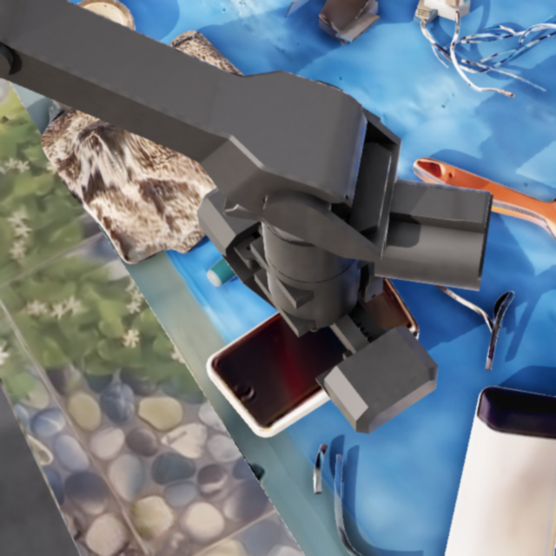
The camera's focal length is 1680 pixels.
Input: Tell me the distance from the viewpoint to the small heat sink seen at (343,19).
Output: 127.0 centimetres
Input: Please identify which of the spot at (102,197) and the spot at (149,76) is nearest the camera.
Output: the spot at (149,76)
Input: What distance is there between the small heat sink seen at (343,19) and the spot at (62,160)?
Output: 23.8 centimetres
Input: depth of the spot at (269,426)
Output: 109.6 centimetres
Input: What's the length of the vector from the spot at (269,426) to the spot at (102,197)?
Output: 22.9 centimetres
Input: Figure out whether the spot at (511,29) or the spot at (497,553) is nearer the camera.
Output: the spot at (497,553)
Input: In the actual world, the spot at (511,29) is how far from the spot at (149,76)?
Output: 49.8 centimetres
